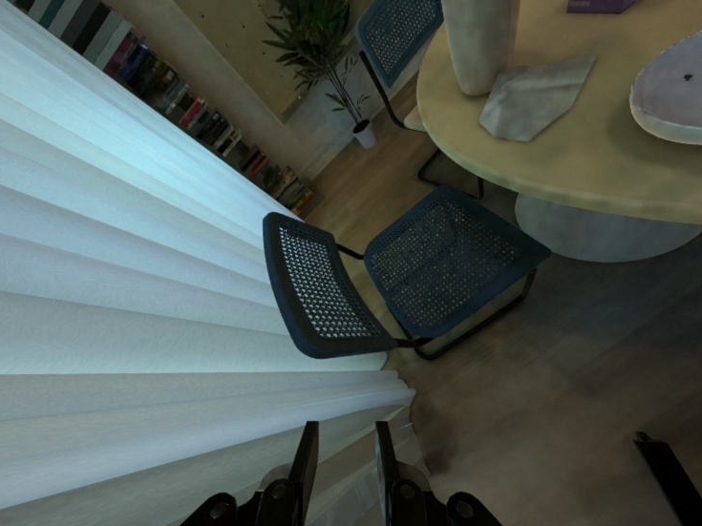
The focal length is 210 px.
- the point at 311,415 → the chair seen at 295,309 length: 25.1 cm
- depth order the point at 70,414 vs the flat angular sheet seen at 542,91 - farther: The flat angular sheet seen at 542,91
- the chair seen at 295,309 z distance from camera: 40.5 cm
- camera range to the point at 9,443: 20.4 cm
